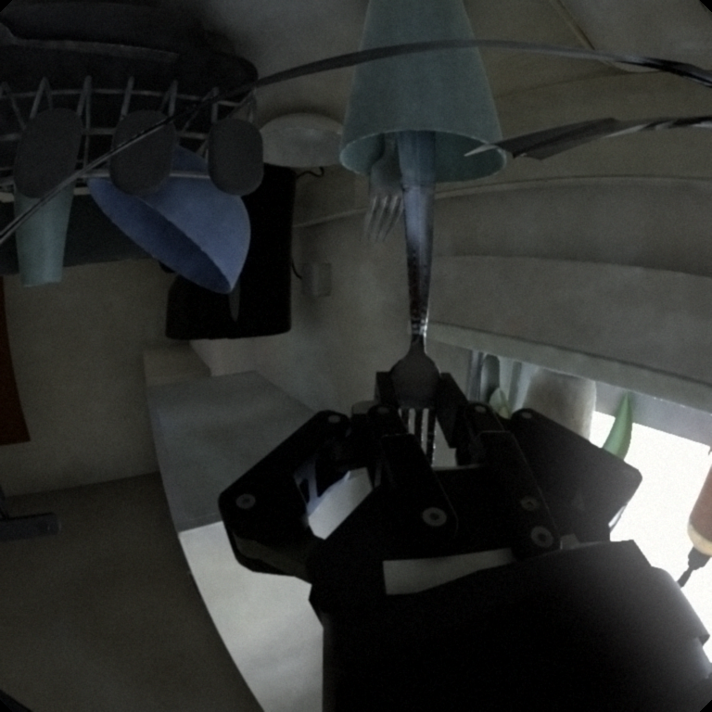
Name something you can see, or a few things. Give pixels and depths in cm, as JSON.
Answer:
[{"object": "silver fork", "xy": [419, 181], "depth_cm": 14.0}]

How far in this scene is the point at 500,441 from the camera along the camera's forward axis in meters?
0.098

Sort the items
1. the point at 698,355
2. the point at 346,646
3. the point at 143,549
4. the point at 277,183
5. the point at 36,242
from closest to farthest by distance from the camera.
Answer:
1. the point at 346,646
2. the point at 698,355
3. the point at 36,242
4. the point at 277,183
5. the point at 143,549

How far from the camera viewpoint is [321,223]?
1.946ft

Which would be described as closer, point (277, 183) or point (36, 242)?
point (36, 242)

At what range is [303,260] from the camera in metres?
0.662

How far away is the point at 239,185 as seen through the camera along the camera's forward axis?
187 mm

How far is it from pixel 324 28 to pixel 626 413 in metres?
0.431

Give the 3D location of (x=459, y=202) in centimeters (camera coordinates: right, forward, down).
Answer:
(11.8, 35.2, -17.6)

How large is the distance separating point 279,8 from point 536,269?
29.9 cm

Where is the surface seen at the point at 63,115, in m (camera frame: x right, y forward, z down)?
(-0.165, 0.106, -0.136)

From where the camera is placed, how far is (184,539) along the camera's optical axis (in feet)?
1.068

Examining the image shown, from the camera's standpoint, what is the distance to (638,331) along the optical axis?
0.674ft

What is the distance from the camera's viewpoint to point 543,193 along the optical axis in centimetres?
26.8

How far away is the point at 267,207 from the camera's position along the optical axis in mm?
511

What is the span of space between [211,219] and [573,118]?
1.054ft

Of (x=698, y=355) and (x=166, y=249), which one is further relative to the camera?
(x=166, y=249)

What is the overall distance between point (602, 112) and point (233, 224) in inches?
12.99
